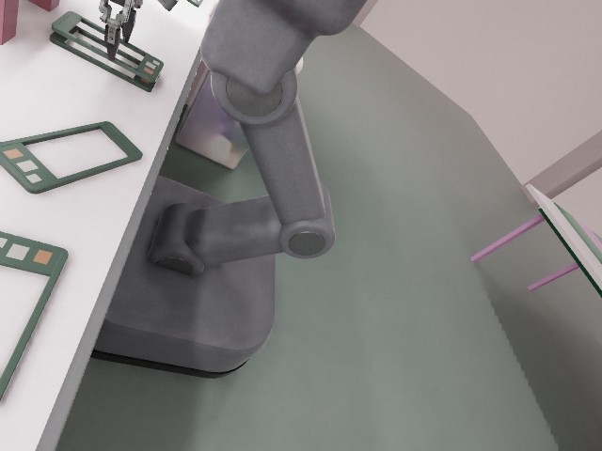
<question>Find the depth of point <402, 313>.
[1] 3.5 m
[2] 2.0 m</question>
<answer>[2] 2.0 m</answer>
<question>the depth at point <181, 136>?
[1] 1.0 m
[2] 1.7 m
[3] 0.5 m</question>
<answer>[2] 1.7 m</answer>
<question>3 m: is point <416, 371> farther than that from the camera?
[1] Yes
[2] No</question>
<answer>[2] No</answer>
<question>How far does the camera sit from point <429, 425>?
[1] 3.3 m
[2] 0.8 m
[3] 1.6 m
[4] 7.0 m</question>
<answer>[3] 1.6 m</answer>
